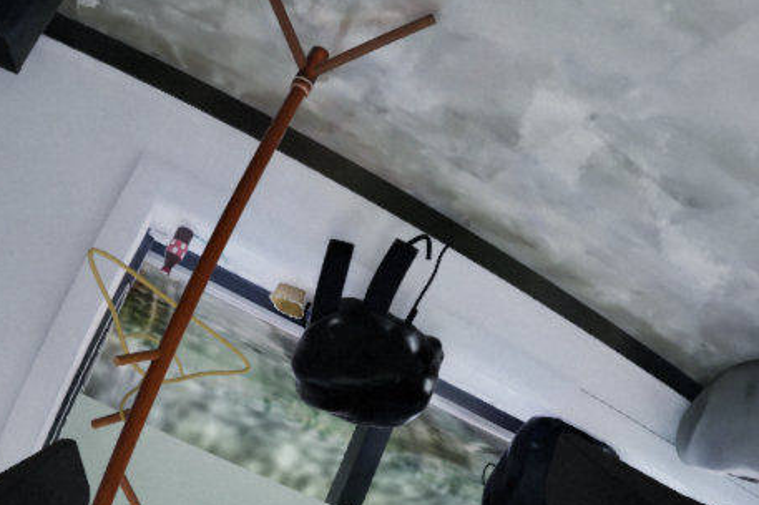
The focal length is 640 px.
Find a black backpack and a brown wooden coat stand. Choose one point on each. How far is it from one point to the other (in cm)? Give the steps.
Black backpack: pixel (374, 357), depth ~ 165.3 cm
Brown wooden coat stand: pixel (195, 289), depth ~ 109.4 cm
Offset in the image plane ~ 37.8 cm
Depth offset = 165.3 - 109.4 = 55.9 cm
Total distance = sqrt(offset in the image plane**2 + depth offset**2) = sqrt(37.8**2 + 55.9**2) = 67.5 cm
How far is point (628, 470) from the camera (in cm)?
9.1
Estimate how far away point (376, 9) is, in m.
1.204
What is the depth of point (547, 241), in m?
1.793
